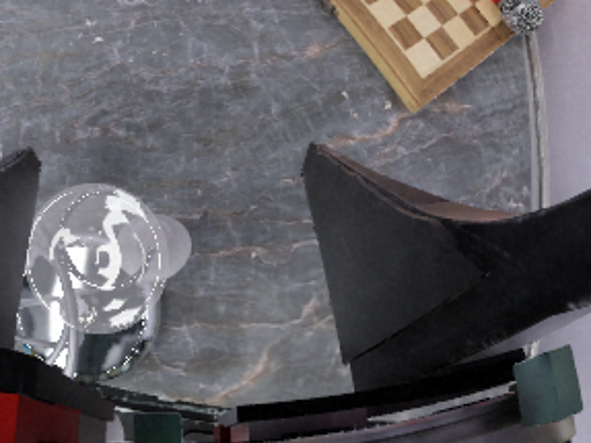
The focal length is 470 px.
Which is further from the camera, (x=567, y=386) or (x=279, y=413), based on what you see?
(x=279, y=413)

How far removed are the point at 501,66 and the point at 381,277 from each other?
49.8cm

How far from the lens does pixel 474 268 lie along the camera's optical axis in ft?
0.240

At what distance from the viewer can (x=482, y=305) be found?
7.4 centimetres

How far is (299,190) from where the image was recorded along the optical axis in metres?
0.457

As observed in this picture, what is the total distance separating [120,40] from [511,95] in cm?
44.8

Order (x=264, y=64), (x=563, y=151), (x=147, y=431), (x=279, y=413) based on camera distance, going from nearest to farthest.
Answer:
(x=147, y=431) < (x=279, y=413) < (x=264, y=64) < (x=563, y=151)

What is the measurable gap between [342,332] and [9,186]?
100 mm

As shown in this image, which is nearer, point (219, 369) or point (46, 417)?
point (46, 417)

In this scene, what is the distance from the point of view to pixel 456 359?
0.082m

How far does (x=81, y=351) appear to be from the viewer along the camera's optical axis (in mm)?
391

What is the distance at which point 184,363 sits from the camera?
0.427 metres

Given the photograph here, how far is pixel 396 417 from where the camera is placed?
45.5cm

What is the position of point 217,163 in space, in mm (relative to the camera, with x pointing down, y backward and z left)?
(-56, -447, 75)

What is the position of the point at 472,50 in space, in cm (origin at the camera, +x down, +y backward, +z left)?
(-17.6, -47.3, -20.3)

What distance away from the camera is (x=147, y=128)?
1.440 ft

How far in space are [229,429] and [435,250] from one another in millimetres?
58

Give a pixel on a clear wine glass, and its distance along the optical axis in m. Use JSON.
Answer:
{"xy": [112, 250], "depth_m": 0.196}
